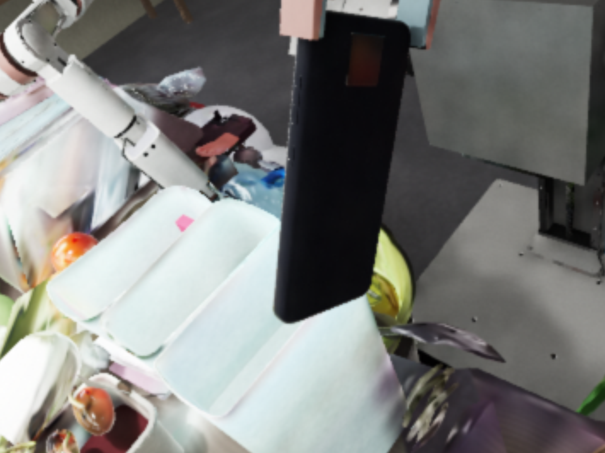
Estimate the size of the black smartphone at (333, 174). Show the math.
Real size ≈ 15.8 cm
Opposite edges: (313, 316), (357, 13)
Apparent size = √((357 − 313)² + (316 − 13)²) = 306 px
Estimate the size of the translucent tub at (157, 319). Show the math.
Real size ≈ 16.1 cm
Opposite edges: (123, 348), (251, 204)
Apparent size = √((251 − 123)² + (348 − 204)²) = 193 px
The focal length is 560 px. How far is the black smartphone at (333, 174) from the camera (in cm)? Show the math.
Distance from the camera = focal length × real size ÷ apparent size = 560 × 15.8 ÷ 306 = 28.9 cm
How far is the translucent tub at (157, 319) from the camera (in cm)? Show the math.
Distance from the camera = focal length × real size ÷ apparent size = 560 × 16.1 ÷ 193 = 46.7 cm
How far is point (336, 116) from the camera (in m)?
0.271
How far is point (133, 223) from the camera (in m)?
0.535
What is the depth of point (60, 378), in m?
0.616
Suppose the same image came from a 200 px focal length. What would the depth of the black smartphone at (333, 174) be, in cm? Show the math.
Distance from the camera = focal length × real size ÷ apparent size = 200 × 15.8 ÷ 306 = 10.3 cm
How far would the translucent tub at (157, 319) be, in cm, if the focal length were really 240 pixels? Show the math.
Distance from the camera = focal length × real size ÷ apparent size = 240 × 16.1 ÷ 193 = 20.0 cm
